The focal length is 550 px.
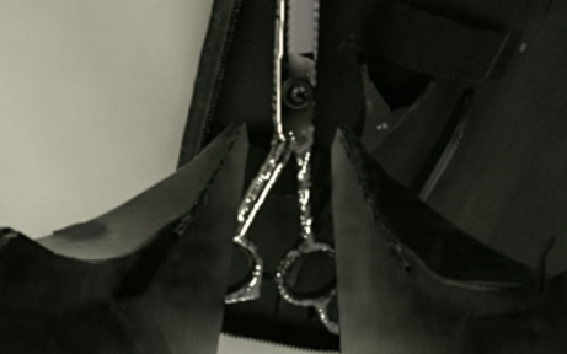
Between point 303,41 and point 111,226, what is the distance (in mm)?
94

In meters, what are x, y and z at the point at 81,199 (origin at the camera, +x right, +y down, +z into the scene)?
(-0.076, 0.008, 0.209)

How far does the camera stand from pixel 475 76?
0.164 metres

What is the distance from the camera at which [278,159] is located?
17.1 cm

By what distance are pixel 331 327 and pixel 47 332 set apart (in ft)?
0.573

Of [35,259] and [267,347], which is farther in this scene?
[267,347]

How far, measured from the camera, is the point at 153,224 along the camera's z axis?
3.15 inches

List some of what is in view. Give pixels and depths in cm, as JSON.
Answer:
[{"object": "silver scissors", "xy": [290, 110], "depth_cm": 16.2}, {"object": "black hair clip", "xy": [383, 118], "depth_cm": 16.7}]

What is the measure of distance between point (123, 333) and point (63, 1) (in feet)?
0.440

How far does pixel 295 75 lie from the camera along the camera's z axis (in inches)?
6.19

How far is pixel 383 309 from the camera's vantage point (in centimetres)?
8.6

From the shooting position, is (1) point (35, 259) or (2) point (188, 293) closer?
(1) point (35, 259)

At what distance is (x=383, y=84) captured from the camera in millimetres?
173

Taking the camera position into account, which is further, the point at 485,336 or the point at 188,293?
the point at 188,293

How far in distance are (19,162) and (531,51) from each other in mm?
180

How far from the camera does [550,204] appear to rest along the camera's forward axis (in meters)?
0.186

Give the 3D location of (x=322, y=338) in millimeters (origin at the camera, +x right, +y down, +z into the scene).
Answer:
(16, 65, 236)

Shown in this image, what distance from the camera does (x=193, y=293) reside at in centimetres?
9.5
